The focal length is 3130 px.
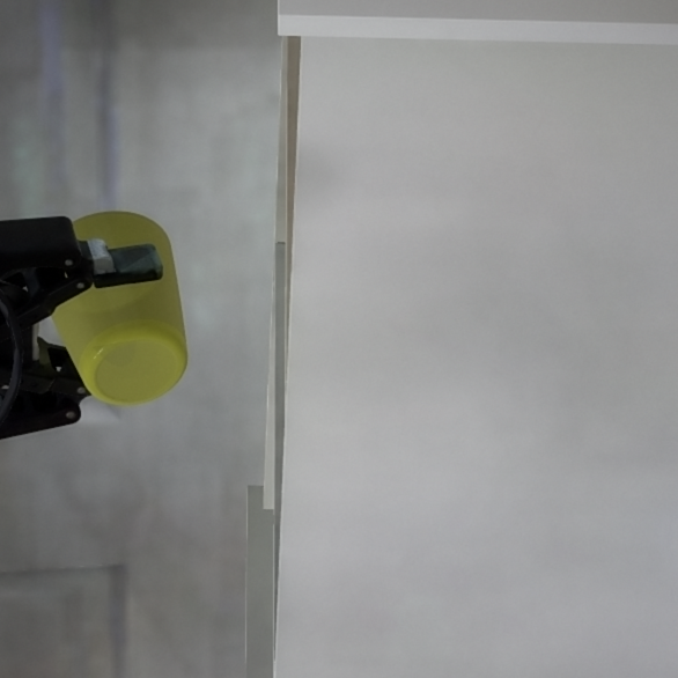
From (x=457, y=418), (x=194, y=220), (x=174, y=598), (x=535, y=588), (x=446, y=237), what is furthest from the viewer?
(x=174, y=598)

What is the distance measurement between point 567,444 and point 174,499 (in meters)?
0.92

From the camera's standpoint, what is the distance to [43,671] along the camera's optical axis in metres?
2.43

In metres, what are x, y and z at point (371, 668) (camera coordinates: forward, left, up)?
(1.516, -0.016, -0.160)

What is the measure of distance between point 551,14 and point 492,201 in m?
0.11

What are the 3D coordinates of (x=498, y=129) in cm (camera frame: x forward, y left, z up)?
(124.0, -6.3, 8.3)

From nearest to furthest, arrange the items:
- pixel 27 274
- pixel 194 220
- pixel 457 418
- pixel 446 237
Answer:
pixel 446 237 → pixel 457 418 → pixel 27 274 → pixel 194 220

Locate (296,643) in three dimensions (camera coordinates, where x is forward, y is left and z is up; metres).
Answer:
(1.500, 0.020, -0.146)

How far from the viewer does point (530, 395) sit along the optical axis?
1.36 m

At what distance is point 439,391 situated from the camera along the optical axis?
1.36 metres

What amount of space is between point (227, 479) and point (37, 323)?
0.63m

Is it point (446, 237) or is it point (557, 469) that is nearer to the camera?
point (446, 237)

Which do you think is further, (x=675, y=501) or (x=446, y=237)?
(x=675, y=501)

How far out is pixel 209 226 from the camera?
6.773ft

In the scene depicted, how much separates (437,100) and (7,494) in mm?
1082

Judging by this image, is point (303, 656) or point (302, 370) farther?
point (303, 656)

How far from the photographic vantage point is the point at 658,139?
49.01 inches

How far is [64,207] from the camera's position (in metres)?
2.05

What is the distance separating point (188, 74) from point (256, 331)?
0.822 feet

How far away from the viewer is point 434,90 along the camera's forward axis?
4.014 feet

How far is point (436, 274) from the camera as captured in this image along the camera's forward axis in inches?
51.33

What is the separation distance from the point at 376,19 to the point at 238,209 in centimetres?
87.7

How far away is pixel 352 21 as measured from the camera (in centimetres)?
118.4
